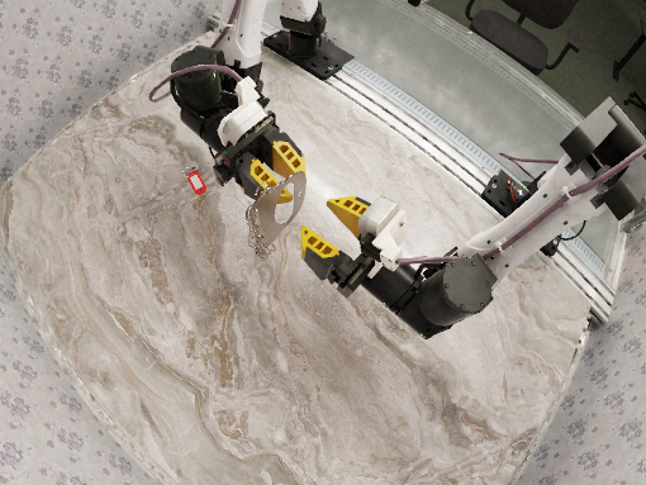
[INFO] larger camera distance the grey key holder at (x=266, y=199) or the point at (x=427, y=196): The point at (x=427, y=196)
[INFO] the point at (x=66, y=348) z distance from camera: 16.9 in
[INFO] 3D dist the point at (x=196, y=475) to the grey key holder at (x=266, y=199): 15.8 in
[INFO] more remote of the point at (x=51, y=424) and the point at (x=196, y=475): The point at (x=196, y=475)
